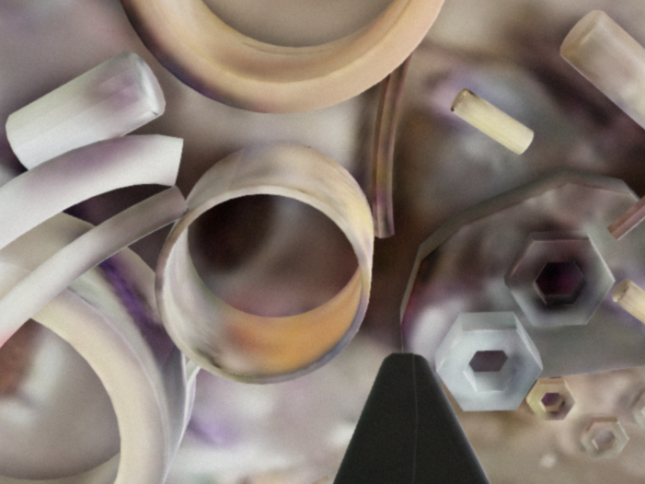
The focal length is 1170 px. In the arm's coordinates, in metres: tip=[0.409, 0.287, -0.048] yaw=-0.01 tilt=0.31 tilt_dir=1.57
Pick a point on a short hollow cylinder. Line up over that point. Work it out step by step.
Short hollow cylinder: at (178, 300)
Spot straight below the gripper: (400, 245)
Gap right in the picture ≈ -0.032 m
Gap up in the picture ≈ -0.003 m
Picture right, in the arm's axes = (cos(yaw), sin(yaw)) = (cos(-0.01), sin(-0.01)) = (1.000, -0.010)
Picture up, in the arm's axes = (-sin(yaw), cos(yaw)) = (0.010, 1.000)
Move = gap right · picture right + gap up · picture up = -0.032 · (1.000, -0.010) + (-0.003) · (0.010, 1.000) = (-0.032, -0.003) m
Target = tip + move = (0.409, 0.287) + (-0.032, -0.003) = (0.377, 0.284) m
Length of the move = √((-0.032)² + (-0.003)²) = 0.032 m
Lined up already (within 0.02 m)? 0.032 ≥ 0.02, so no
